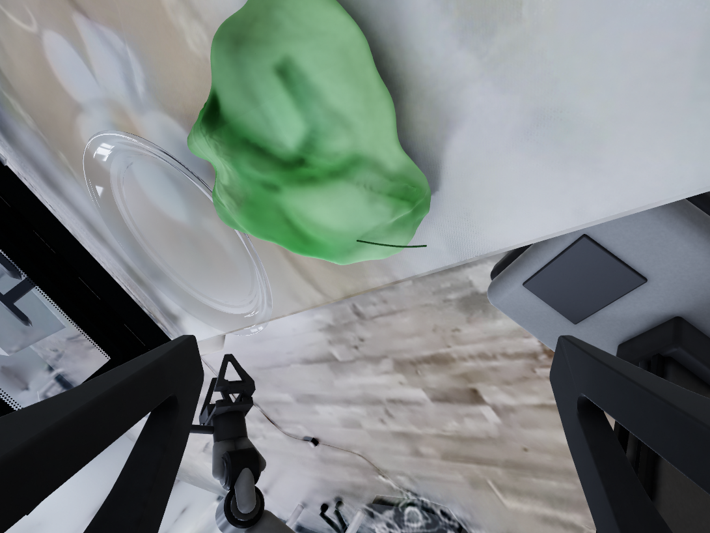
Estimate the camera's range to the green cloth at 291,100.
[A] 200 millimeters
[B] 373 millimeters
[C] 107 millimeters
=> A
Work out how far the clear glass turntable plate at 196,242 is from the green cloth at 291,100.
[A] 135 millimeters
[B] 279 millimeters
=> B
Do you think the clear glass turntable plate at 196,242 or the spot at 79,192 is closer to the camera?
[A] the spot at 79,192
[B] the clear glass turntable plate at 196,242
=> B
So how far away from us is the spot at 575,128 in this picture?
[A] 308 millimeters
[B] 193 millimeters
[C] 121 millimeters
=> B
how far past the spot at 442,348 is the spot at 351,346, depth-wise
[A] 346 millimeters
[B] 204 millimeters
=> A
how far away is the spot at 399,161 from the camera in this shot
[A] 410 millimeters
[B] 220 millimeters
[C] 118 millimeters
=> B
